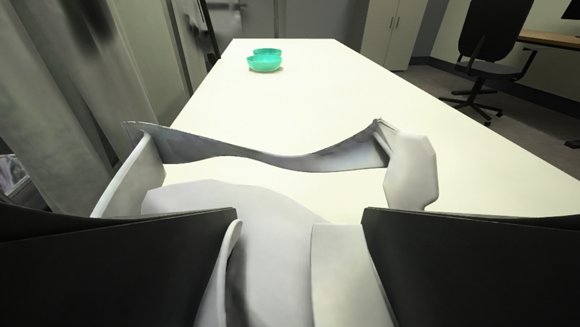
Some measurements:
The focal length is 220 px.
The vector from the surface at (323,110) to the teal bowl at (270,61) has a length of 534 mm.
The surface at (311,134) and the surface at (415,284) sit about 455 mm from each other.
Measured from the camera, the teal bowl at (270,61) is 1007 mm away.
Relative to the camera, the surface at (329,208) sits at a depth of 327 mm.
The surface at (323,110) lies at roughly 615 mm from the camera.
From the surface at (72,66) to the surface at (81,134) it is 182 mm.
